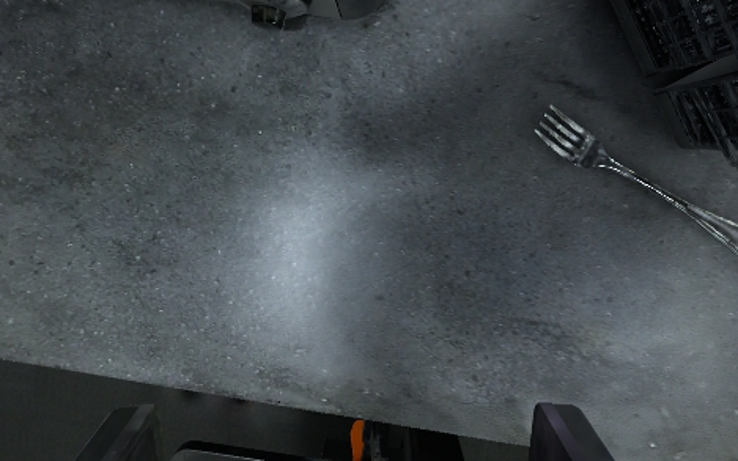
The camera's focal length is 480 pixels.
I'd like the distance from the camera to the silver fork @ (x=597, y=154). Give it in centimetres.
34.9 centimetres.
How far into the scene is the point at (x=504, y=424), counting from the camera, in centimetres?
38.2 centimetres.
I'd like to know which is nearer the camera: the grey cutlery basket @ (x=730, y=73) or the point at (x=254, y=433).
The grey cutlery basket @ (x=730, y=73).
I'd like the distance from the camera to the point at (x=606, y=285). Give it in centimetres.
36.4 centimetres.
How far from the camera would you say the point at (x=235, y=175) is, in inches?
14.3 inches.
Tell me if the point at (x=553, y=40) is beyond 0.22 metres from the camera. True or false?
True.
